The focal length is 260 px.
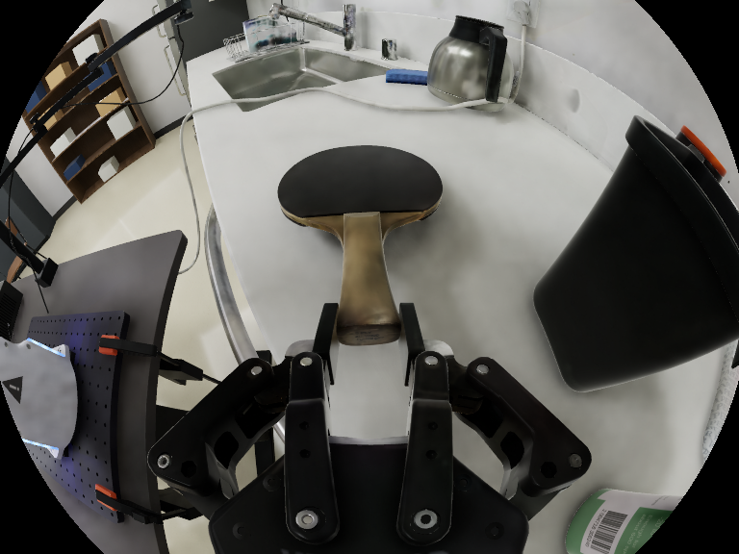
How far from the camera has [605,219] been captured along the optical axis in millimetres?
100

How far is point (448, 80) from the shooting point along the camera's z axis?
1.161 feet

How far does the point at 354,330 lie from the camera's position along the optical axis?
120 millimetres

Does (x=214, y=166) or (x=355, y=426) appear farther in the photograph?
(x=214, y=166)

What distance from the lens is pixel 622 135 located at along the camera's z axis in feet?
0.886

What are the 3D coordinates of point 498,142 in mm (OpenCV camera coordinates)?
(194, -201, 329)

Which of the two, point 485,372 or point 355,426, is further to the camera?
point 355,426

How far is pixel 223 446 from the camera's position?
7.3 cm

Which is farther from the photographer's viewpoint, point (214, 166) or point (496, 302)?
point (214, 166)

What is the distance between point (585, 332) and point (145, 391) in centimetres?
43.3

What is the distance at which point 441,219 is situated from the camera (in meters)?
0.243

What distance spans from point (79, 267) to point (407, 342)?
2.192 ft

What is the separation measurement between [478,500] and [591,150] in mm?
593

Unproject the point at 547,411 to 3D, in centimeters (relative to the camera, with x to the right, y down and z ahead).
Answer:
(5.8, 4.4, 6.4)

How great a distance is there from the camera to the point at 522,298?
19.9cm

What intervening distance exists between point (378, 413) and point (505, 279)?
151 mm

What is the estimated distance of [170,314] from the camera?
1114mm
